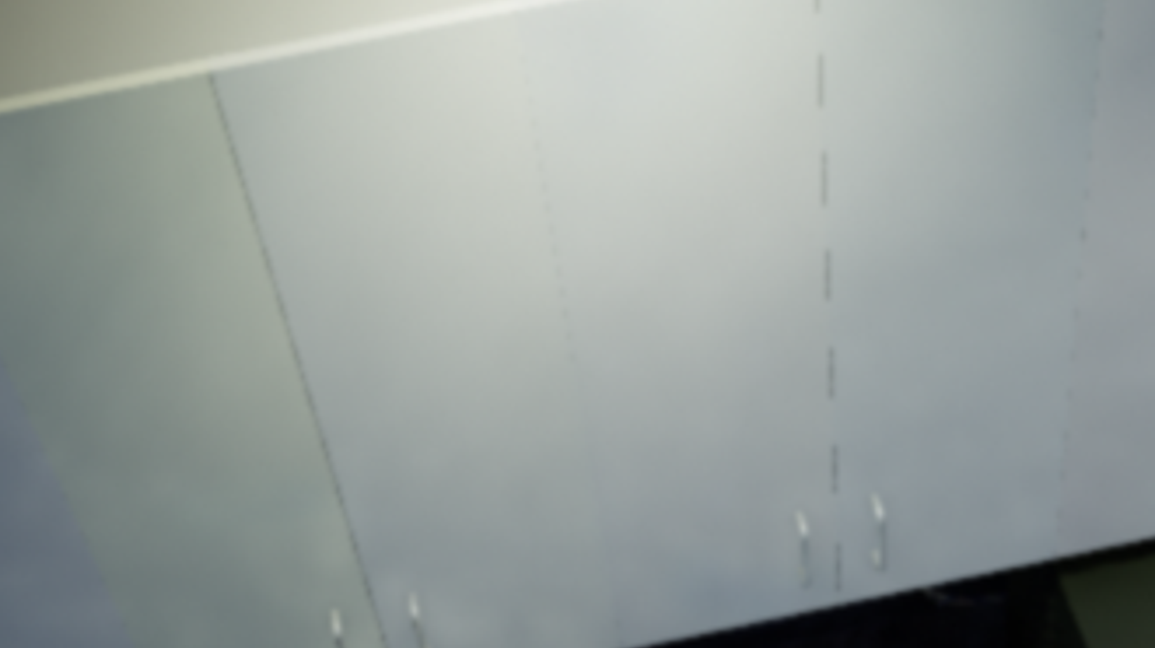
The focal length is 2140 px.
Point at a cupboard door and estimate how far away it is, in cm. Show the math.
Location: (243, 527)
Opposite edges: (42, 443), (297, 364)
Apparent span = sqrt((297 - 42)^2 + (443 - 364)^2) = 267 px
Real span: about 26.5 cm
Distance = focal length * real span / apparent span = 2140 * 26.5 / 267 = 212.4 cm
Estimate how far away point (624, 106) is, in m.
1.944
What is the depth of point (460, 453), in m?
2.244
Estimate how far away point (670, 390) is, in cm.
223.4
